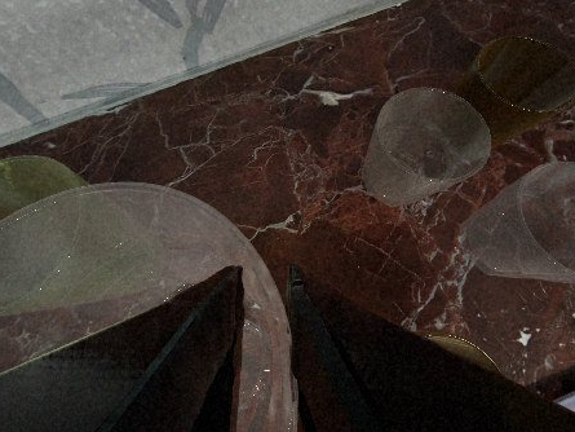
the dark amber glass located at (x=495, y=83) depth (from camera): 27.2 cm.
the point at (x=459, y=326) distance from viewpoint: 26.4 cm.
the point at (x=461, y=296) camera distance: 27.0 cm.
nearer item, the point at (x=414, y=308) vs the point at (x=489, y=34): The point at (x=414, y=308).
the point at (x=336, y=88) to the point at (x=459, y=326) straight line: 27.3 cm.
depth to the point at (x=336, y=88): 33.1 cm.
